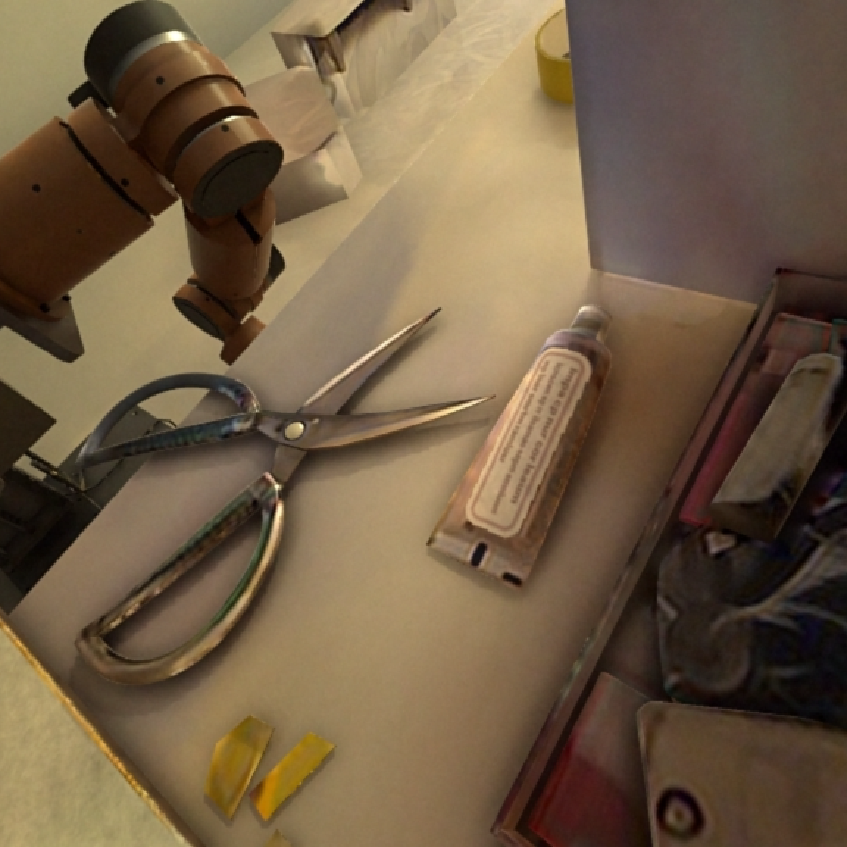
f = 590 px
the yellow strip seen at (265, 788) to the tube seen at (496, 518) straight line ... 4 inches
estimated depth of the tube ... 8 inches
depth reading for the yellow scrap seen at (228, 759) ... 8 inches
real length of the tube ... 4 inches
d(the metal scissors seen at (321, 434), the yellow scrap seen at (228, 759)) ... 5 inches
